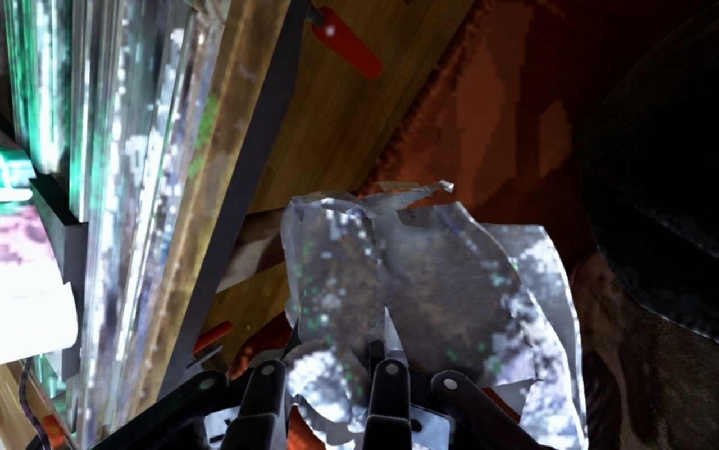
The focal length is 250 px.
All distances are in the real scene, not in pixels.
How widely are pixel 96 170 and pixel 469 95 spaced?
1.218 feet

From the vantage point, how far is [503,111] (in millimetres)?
315

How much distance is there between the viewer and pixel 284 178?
1.095 m

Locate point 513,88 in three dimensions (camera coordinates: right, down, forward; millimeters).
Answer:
(189, -167, 308)

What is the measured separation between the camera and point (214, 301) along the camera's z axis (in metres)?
1.503

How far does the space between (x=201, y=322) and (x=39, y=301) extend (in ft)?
0.505

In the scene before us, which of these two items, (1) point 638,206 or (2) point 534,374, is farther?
(1) point 638,206

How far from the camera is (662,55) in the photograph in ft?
0.666

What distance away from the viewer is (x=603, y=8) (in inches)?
10.45

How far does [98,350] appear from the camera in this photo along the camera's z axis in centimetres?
18.8

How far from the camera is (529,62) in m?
0.298

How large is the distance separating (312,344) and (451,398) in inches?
2.07

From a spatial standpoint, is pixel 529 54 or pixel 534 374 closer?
pixel 534 374

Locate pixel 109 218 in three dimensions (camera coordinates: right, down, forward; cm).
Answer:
(-13.2, -0.3, 13.3)

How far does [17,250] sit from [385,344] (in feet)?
0.707

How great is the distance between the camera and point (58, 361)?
19.9cm

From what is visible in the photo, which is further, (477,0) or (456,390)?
(477,0)
